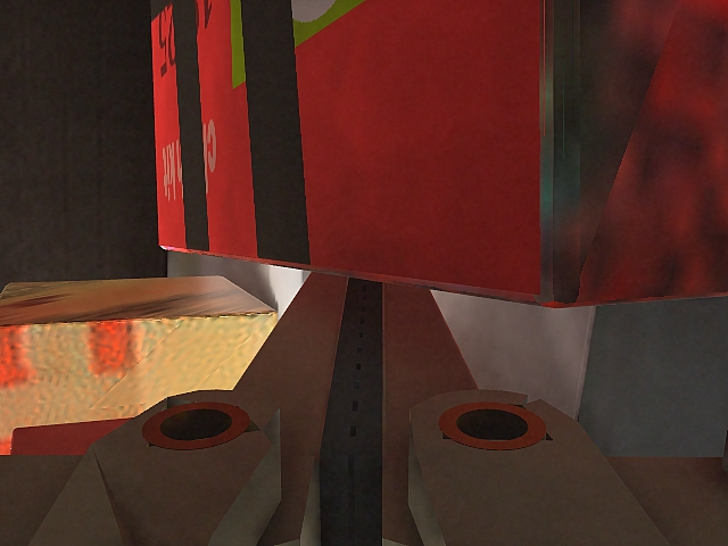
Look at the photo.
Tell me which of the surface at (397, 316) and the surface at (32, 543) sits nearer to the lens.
surface at (32, 543)
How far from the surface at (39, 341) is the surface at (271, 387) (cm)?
24.7
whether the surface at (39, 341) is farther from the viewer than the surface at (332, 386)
Yes.
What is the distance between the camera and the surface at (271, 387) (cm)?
6.1
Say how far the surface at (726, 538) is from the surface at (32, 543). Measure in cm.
3.5
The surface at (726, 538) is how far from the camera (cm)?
4.0
